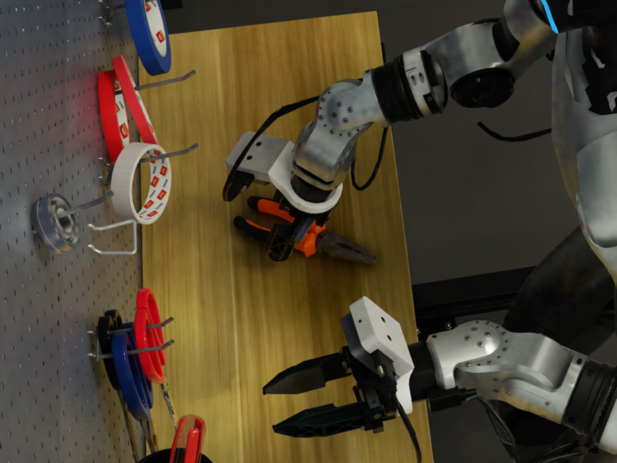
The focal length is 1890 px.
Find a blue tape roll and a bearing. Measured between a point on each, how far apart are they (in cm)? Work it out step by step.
Blue tape roll: at (155, 40), depth: about 204.4 cm
Bearing: at (50, 226), depth: about 146.7 cm
Offset across the image: about 20.5 cm
Depth offset = 204.4 - 146.7 = 57.7 cm
Total distance = sqrt(offset across the image^2 + depth offset^2) = sqrt(20.5^2 + 57.7^2) = 61.2 cm
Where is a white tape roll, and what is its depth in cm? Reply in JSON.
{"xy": [123, 171], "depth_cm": 184.3}
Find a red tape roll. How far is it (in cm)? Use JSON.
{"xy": [143, 116], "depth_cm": 188.4}
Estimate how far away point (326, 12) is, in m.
3.17
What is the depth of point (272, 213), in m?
2.08
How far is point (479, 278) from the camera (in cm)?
262.7
